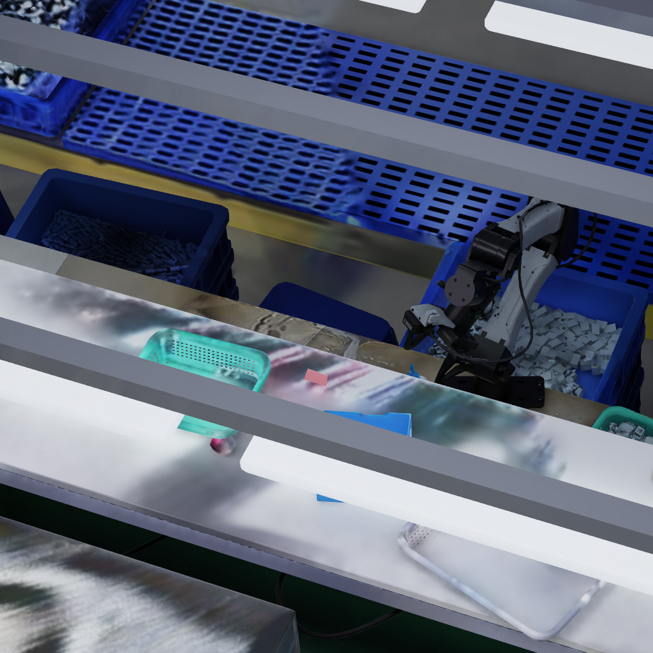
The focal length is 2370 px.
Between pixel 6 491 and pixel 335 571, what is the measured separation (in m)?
0.985

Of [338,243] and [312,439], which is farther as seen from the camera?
[338,243]

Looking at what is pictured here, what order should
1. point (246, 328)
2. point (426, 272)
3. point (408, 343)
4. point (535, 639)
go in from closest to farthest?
point (535, 639), point (408, 343), point (246, 328), point (426, 272)

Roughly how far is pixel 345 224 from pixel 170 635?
88.75 inches

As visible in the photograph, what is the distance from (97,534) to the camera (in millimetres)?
4308

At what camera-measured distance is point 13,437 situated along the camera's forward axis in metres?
3.807

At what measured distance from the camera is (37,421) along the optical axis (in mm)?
3825

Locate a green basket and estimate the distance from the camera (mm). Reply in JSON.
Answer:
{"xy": [260, 369], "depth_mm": 3830}

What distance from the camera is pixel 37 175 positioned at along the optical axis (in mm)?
5965

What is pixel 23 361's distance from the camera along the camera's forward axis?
9.965 ft

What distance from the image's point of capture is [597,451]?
3.723 meters

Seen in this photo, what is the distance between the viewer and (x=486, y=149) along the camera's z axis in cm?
277.1

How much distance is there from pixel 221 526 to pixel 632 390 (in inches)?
58.32

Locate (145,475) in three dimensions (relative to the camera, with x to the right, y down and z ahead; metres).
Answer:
(-0.286, 0.235, 3.741)

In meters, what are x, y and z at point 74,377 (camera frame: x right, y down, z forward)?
(-0.321, 0.064, 3.017)

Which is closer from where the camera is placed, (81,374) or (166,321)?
(81,374)

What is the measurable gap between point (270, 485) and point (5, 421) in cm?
45.7

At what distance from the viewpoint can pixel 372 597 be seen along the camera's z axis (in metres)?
3.625
